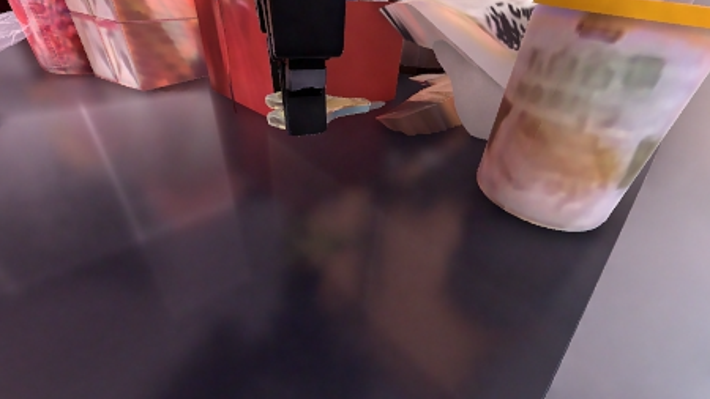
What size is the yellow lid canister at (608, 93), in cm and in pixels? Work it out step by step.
Real size ≈ 12.1 cm
Edge pixels: (561, 230), (634, 18)
Apparent size = √((634 − 561)² + (230 − 18)²) = 224 px
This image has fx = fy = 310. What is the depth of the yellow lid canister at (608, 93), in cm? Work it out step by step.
Depth = focal length × real size ÷ apparent size = 310 × 12.1 ÷ 224 = 16.7 cm
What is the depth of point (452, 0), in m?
0.282
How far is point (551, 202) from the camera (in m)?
0.201
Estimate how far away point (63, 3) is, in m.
0.320
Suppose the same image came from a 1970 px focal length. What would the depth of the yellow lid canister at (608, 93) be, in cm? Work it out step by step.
Depth = focal length × real size ÷ apparent size = 1970 × 12.1 ÷ 224 = 106.4 cm
